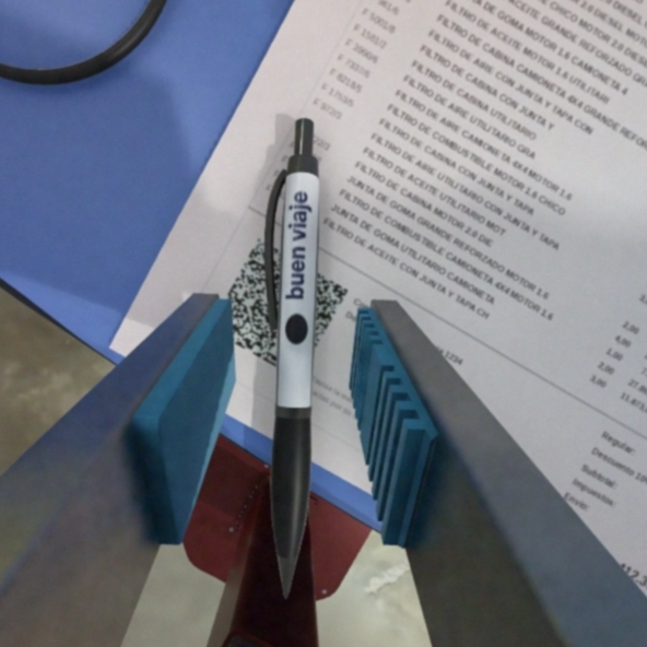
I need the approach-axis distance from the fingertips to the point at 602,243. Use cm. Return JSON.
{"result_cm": 3.4}
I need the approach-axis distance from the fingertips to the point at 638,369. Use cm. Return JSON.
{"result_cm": 1.9}
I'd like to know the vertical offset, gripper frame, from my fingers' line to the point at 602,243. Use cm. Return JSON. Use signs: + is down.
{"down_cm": -1.8}
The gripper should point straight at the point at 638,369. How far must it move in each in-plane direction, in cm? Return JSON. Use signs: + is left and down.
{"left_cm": -10.3, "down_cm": 1.6}
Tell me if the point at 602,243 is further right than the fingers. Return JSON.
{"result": true}
